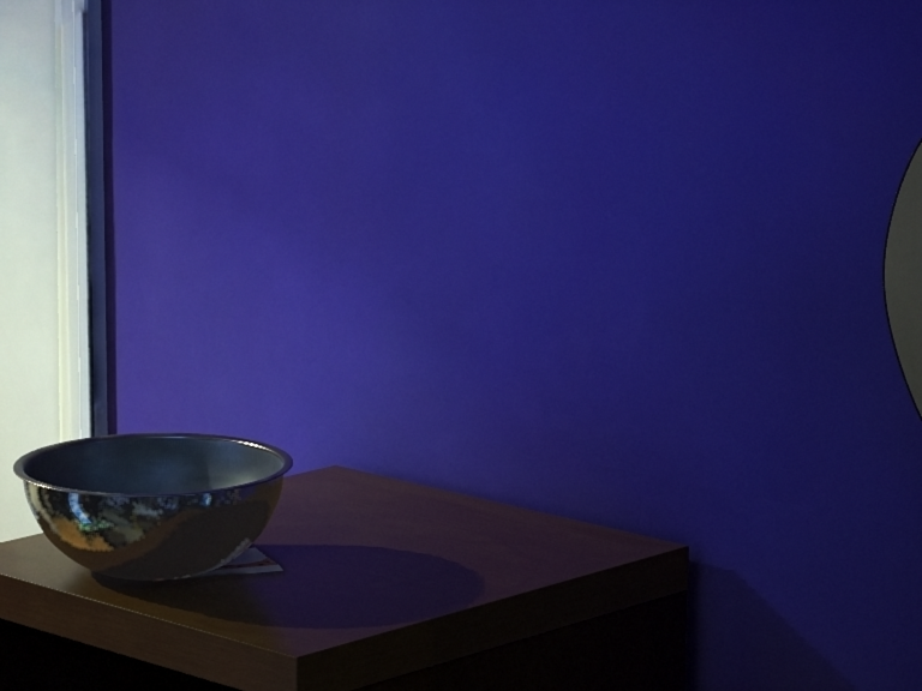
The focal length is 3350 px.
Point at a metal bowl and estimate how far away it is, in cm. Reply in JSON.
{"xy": [127, 506], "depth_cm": 228.5}
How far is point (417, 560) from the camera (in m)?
2.411
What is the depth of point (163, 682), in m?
2.574
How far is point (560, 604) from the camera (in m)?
2.358
